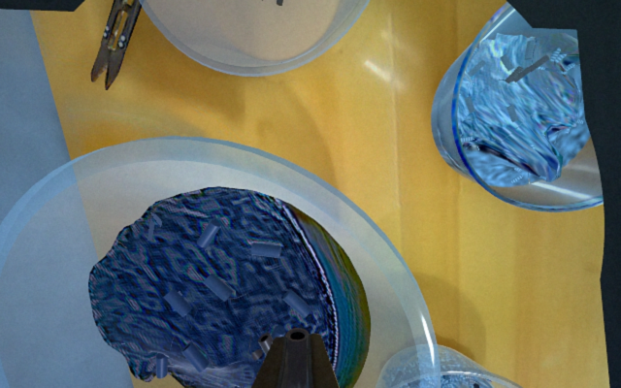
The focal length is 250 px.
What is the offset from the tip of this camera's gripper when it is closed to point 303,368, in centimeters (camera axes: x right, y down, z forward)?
(0.2, 0.5, -0.4)

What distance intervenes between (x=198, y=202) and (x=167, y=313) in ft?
0.28

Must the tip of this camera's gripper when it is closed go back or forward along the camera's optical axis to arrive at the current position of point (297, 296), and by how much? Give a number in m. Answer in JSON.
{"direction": "forward", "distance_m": 0.082}

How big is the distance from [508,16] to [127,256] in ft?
1.02

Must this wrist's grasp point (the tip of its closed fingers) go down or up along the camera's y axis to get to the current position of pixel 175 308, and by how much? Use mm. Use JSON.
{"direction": "down", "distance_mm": 25}

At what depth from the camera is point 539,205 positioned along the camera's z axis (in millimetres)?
151

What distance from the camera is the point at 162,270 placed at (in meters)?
0.19

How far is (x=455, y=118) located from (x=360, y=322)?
0.496 feet

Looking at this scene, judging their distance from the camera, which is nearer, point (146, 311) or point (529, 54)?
point (529, 54)

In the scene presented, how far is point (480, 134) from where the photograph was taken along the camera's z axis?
0.18m

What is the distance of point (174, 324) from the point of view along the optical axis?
0.18 metres

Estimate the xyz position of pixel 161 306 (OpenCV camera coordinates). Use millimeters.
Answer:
(-112, 84, 187)

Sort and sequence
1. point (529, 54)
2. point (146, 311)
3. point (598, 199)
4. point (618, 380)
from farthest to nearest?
point (146, 311) > point (529, 54) > point (598, 199) > point (618, 380)

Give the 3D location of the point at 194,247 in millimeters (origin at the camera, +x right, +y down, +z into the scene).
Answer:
(-86, 40, 184)

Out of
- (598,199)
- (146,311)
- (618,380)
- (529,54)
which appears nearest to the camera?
(618,380)

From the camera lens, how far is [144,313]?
193mm

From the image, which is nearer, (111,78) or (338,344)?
(338,344)

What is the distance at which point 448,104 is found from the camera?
0.497 feet

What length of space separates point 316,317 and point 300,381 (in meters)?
0.09

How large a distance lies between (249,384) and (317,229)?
131 mm

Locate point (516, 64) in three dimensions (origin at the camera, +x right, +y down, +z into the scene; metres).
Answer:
(0.145, -0.091, 0.175)

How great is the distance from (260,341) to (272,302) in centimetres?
2.5

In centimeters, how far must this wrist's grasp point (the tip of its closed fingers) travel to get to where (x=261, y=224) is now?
9.9

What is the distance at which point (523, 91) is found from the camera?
174 millimetres

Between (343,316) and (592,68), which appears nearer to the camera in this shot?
(592,68)

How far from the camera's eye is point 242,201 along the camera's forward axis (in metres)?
0.18

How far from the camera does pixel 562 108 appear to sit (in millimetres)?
164
